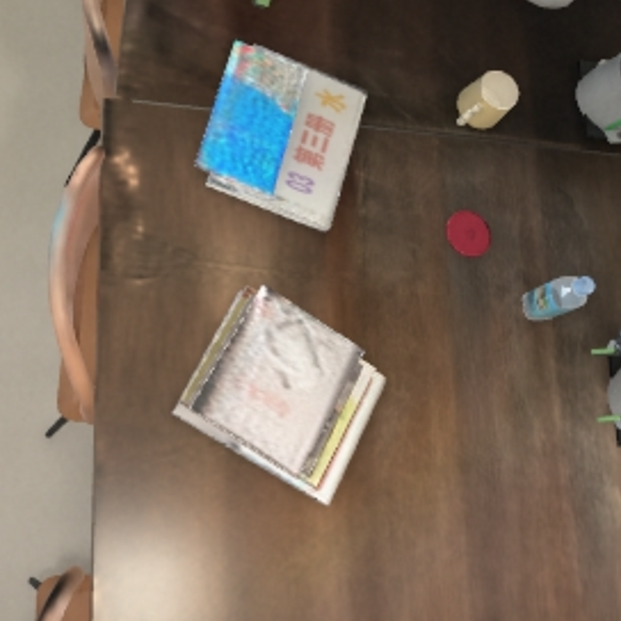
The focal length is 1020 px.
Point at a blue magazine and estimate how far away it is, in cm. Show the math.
Pixel: (247, 126)
Endpoints: (214, 106), (291, 131)
Apparent size = √((291 - 214)² + (131 - 106)²) = 81 px
Physical size ≈ 15.0 cm
Depth = focal length · physical size / apparent size = 1020 · 15.0 / 81 = 188.9 cm
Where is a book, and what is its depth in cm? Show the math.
Pixel: (295, 400)
Endpoints: (242, 445), (316, 319)
Apparent size = √((316 - 242)² + (445 - 319)²) = 146 px
Physical size ≈ 24.3 cm
Depth = focal length · physical size / apparent size = 1020 · 24.3 / 146 = 169.8 cm
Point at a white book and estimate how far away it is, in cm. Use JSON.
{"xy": [304, 195], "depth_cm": 184.2}
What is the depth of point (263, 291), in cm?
170.0
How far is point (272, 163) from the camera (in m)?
1.844
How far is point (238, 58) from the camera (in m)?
1.903
